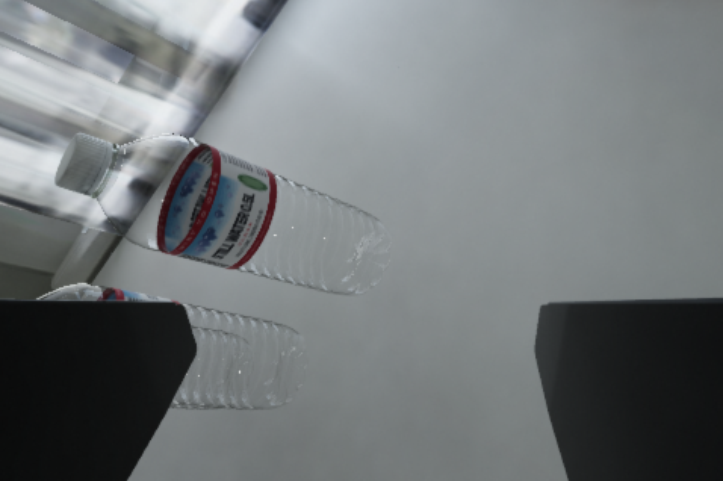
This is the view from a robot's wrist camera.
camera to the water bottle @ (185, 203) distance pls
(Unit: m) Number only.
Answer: 0.260
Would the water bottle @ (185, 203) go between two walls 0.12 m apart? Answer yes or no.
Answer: yes
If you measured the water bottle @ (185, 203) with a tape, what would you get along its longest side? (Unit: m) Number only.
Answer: 0.171
